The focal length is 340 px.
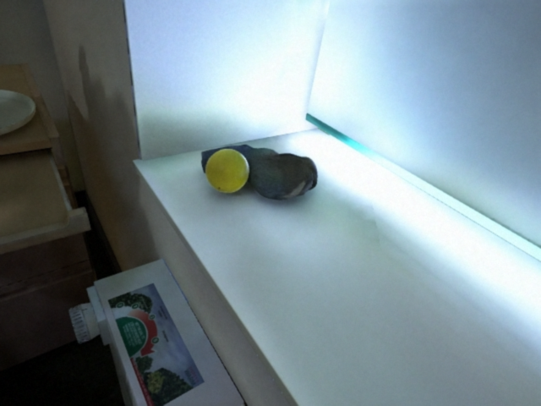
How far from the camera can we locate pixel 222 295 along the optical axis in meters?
0.394

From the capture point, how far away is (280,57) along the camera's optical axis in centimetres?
65.6

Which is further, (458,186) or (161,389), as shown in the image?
(458,186)

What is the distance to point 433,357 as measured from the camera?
0.359m

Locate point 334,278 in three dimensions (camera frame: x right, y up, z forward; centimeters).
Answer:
(8.1, -9.6, 43.2)

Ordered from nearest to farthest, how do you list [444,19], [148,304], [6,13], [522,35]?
[522,35] → [444,19] → [148,304] → [6,13]

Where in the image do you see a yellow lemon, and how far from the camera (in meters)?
(231, 169), 0.513 meters

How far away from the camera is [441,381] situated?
13.34 inches

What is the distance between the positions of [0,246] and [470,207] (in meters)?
0.703

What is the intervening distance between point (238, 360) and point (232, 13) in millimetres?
527

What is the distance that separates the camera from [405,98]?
549 millimetres

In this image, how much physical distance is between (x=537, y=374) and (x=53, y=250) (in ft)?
3.063

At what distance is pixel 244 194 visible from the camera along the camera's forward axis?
0.558 meters

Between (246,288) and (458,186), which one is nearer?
(246,288)

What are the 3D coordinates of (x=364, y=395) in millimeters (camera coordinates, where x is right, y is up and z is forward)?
(88, -179, 318)

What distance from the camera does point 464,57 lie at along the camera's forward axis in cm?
46.4

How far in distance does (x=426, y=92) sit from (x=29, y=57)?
1326mm

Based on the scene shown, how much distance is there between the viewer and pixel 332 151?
73.1cm
